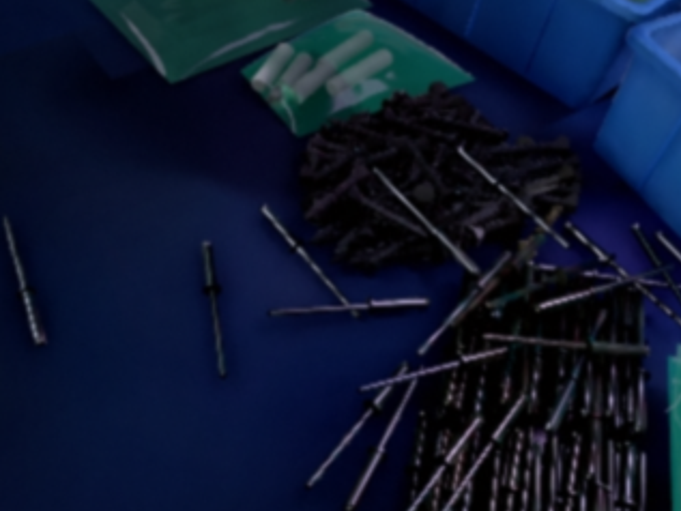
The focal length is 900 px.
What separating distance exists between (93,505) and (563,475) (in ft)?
0.385

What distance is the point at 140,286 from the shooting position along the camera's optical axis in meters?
0.262

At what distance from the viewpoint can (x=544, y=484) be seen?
23.6cm

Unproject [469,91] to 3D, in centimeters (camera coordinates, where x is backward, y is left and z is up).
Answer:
(-33.8, -4.6, 6.0)

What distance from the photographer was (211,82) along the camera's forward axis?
323 mm

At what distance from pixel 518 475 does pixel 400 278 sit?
0.071 meters

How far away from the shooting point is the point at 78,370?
0.791ft

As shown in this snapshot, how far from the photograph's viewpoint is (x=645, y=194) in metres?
0.311

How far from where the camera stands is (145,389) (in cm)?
24.1

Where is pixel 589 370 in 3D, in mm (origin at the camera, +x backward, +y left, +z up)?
(-255, -65, -31)

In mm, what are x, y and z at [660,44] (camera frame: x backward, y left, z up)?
(-303, -100, 67)

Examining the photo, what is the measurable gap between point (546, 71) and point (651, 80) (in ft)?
0.161

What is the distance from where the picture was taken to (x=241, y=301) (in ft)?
0.866

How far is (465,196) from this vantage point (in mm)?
292

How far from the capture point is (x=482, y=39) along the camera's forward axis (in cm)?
35.0
